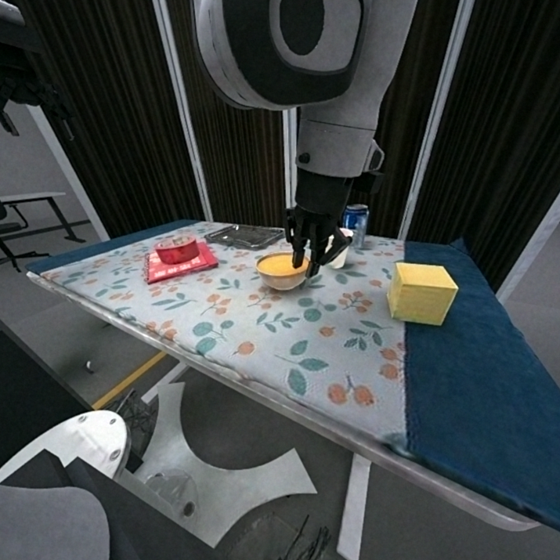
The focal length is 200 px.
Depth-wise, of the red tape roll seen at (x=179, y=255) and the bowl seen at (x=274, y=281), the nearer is the bowl.
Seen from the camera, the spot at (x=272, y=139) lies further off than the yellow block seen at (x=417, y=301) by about 0.514 m.
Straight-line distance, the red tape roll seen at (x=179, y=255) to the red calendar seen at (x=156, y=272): 0.070 m.
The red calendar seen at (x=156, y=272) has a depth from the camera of 0.502 m.
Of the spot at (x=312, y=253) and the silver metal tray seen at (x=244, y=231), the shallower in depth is the spot at (x=312, y=253).
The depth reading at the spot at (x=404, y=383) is 0.229 m.
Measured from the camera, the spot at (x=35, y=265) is 0.617 m away.
